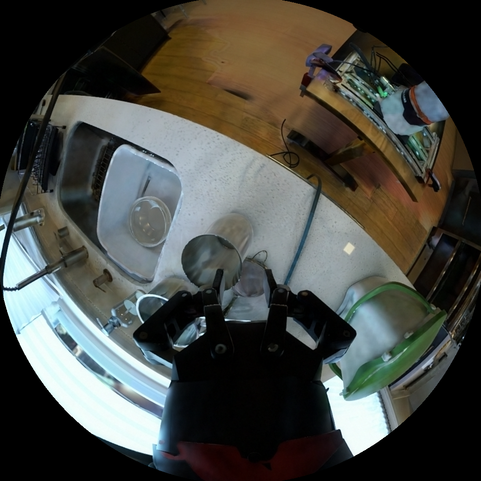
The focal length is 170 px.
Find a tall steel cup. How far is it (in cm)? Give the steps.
Position in the image: (230, 236)
Edge pixels: (189, 240), (244, 259)
Size in the image = sqrt((244 - 189)**2 + (259 - 240)**2) = 58 px
True size ~ 7.9 cm
Distance from the camera = focal length * true size / size in the image = 170 * 7.9 / 58 = 23.2 cm
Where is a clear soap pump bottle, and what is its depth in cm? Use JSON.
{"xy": [121, 317], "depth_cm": 33.7}
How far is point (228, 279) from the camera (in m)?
0.225
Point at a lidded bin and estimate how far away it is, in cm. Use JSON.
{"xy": [378, 348], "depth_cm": 17.5}
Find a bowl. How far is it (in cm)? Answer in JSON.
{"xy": [153, 224], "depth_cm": 62.4}
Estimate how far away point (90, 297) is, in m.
0.408
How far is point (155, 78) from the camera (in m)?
0.944
